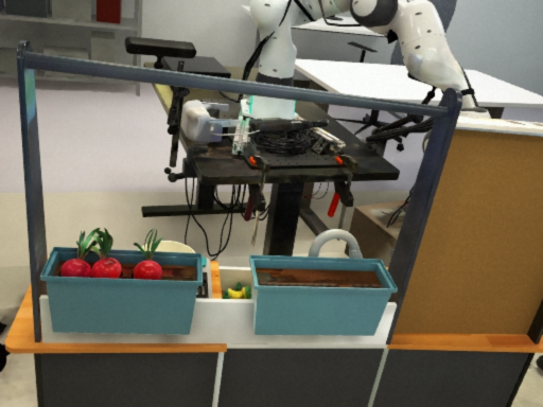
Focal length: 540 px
1. How much distance separates the camera from the teal planter at (278, 305)? Round it. Tell me briefly.
Approximately 95cm.
2. What's the distance between the spot at pixel (221, 387) and the spot at pixel (105, 387)? Round it. Tell me briefly.
Roughly 22cm.
3. The grey curved tube at (346, 235) is less than 170cm from camera, true?
Yes
4. Please determine how far apart the spot at pixel (367, 88) and the grey curved tube at (346, 235) are. Round it. Tell me briefly.
roughly 156cm
5. Depth of the radish at (151, 271) from the viewer? Round it. Tell me briefly.
92cm or so.
6. How far is the spot at pixel (17, 400) from where the picture was taken? Round it. Tell me briefly.
154cm or so.
7. between the spot at pixel (471, 170) and the spot at pixel (404, 4) which is further from camera
Answer in a sentence.
The spot at pixel (404, 4) is more distant.
8. does the spot at pixel (514, 242) sit further than 44cm away from the lens
Yes
